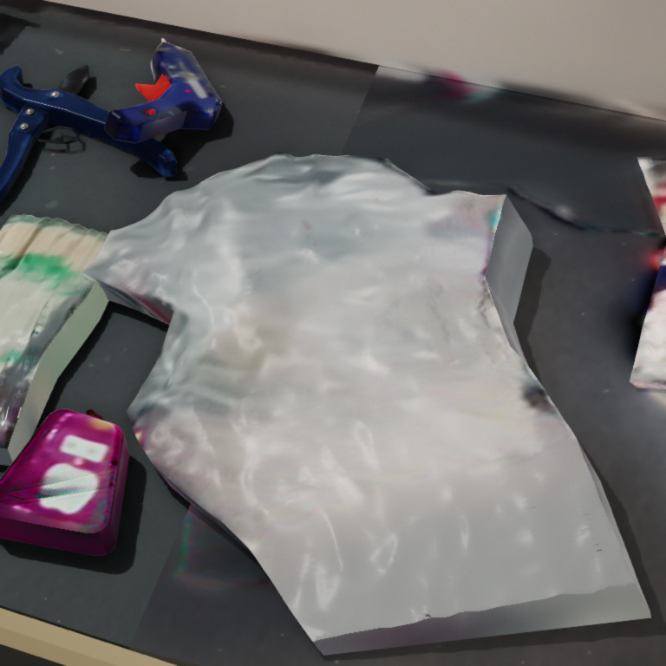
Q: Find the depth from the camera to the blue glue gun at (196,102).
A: around 1.45 m
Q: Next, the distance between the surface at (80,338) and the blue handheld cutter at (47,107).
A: around 0.27 m
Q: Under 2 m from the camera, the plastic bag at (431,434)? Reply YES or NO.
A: YES
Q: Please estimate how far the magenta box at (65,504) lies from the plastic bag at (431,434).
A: around 0.26 m
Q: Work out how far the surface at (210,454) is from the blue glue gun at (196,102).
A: around 0.39 m
